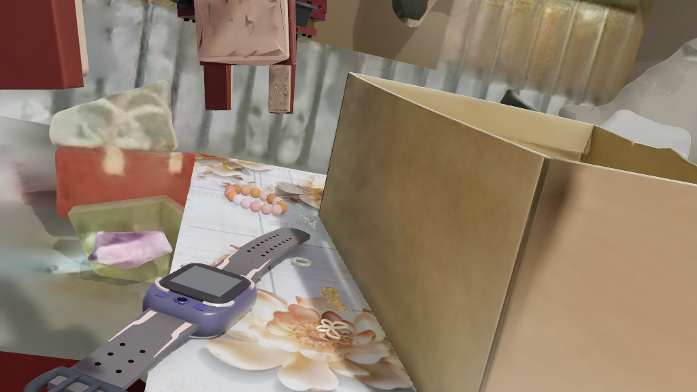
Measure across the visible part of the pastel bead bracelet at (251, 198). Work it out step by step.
Actual size ≈ 5.3 cm
Endpoints: (224, 190), (286, 209)
Size in pixels = sqrt((286 - 224)^2 + (209 - 190)^2) = 65 px
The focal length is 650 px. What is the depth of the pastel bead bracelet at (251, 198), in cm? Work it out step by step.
Depth = focal length * actual size / size in pixels = 650 * 5.3 / 65 = 53.0 cm
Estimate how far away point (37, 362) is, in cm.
67.1
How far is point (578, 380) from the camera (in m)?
0.24
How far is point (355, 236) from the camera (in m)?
0.41
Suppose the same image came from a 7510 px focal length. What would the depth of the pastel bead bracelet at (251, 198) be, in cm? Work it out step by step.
Depth = focal length * actual size / size in pixels = 7510 * 5.3 / 65 = 612.4 cm
